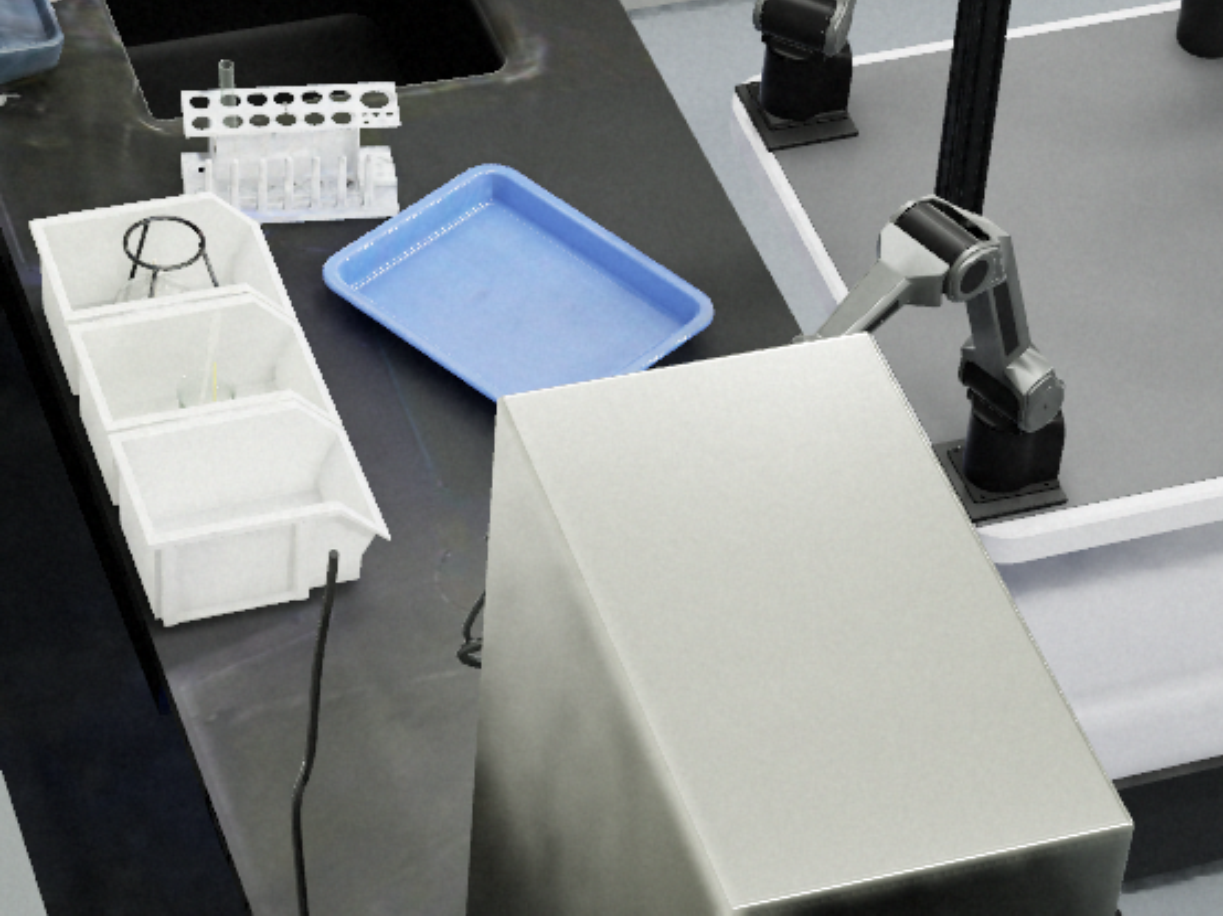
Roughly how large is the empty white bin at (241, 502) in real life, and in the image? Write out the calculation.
Actual size ≈ 24.1 cm
Opposite edges: (123, 533), (368, 484)
Apparent size = √((368 − 123)² + (533 − 484)²) = 250 px
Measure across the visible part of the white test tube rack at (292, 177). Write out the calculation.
Actual size ≈ 22.5 cm
Opposite edges: (181, 159), (390, 149)
Apparent size = √((390 − 181)² + (159 − 149)²) = 209 px
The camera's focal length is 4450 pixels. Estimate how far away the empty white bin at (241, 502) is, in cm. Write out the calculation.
Distance from the camera = focal length × actual size ÷ apparent size = 4450 × 24.1 ÷ 250 = 429.0 cm
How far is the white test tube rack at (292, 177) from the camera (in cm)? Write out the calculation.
Distance from the camera = focal length × actual size ÷ apparent size = 4450 × 22.5 ÷ 209 = 479.1 cm
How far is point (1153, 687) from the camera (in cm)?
492.4
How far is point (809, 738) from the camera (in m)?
3.219
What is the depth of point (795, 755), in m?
3.206
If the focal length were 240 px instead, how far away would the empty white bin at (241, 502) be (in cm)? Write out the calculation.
Distance from the camera = focal length × actual size ÷ apparent size = 240 × 24.1 ÷ 250 = 23.1 cm
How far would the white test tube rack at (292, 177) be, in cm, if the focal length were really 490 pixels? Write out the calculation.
Distance from the camera = focal length × actual size ÷ apparent size = 490 × 22.5 ÷ 209 = 52.8 cm
